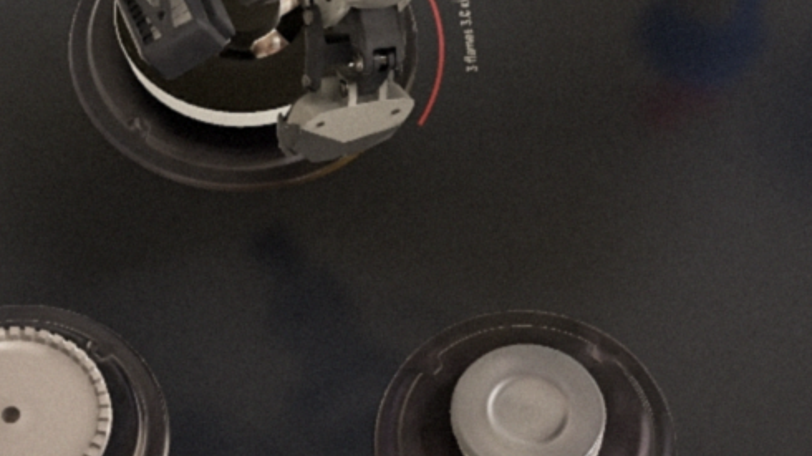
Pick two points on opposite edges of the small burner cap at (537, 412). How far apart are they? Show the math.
True size ≈ 7.5 cm
Edge pixels: (450, 412), (604, 412)
Size in the image = 604 - 450 = 154 px
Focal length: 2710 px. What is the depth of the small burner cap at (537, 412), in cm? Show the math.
Depth = focal length * true size / size in the image = 2710 * 7.5 / 154 = 132.0 cm
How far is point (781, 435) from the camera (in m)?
1.352
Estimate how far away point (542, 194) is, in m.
1.423
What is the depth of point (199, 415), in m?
1.343
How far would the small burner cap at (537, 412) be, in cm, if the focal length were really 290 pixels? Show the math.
Depth = focal length * true size / size in the image = 290 * 7.5 / 154 = 14.1 cm
